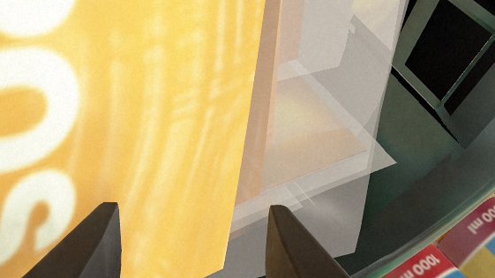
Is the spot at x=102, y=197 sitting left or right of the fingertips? left
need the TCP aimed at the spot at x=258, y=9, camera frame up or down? up
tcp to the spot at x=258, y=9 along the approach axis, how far approximately 5 centimeters
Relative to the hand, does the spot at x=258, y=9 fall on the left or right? right
